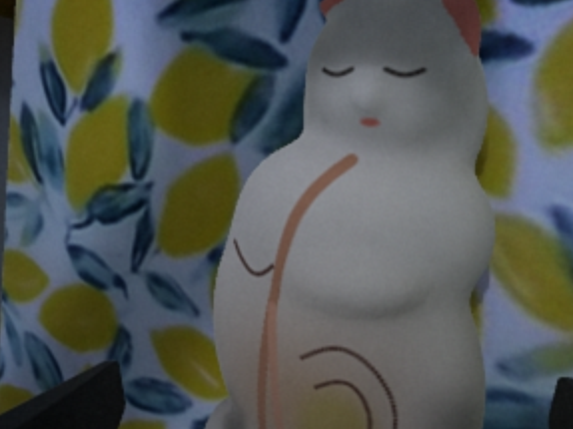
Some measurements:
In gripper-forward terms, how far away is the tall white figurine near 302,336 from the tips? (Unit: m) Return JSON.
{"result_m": 0.025}
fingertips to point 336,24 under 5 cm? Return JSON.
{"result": false}
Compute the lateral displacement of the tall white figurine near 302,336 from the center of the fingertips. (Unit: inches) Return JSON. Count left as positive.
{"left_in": 0.4}
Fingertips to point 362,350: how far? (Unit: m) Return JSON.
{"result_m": 0.023}
